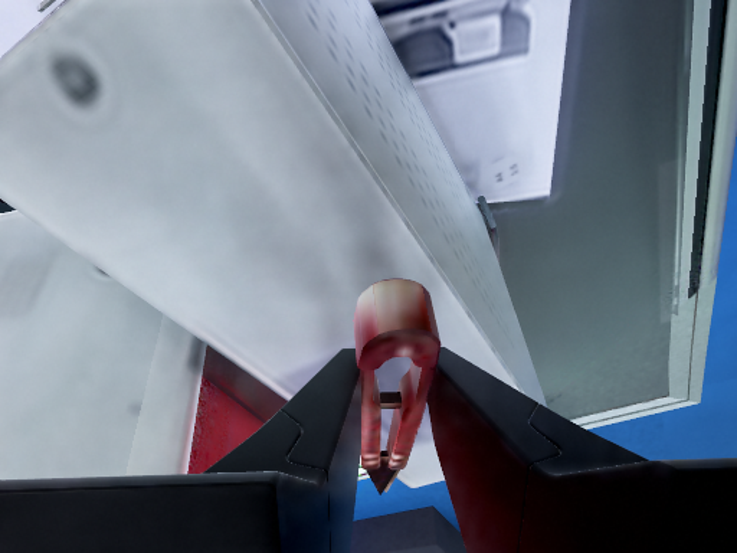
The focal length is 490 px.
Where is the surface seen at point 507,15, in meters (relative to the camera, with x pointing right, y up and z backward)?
(0.066, 0.125, -0.232)

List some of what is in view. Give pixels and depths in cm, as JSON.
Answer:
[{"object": "red snips", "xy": [385, 323], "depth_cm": 8.7}]

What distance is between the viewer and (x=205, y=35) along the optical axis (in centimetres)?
8.3

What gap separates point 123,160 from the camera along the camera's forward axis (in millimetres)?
99

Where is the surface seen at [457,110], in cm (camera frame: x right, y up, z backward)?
(4.9, 9.1, -26.6)

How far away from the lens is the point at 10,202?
10.5 centimetres

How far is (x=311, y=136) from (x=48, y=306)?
11.7cm

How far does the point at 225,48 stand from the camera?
0.085 meters

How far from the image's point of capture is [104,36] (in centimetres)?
8.2

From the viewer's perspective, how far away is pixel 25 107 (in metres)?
0.091

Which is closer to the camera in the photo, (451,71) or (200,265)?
(200,265)

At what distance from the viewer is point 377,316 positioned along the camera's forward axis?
8.9 cm

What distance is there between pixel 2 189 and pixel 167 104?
44 millimetres

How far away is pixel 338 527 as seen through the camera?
7.0cm

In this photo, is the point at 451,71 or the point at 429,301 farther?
the point at 451,71

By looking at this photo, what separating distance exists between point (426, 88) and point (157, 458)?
0.700ft

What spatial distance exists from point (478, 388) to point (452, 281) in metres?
0.055
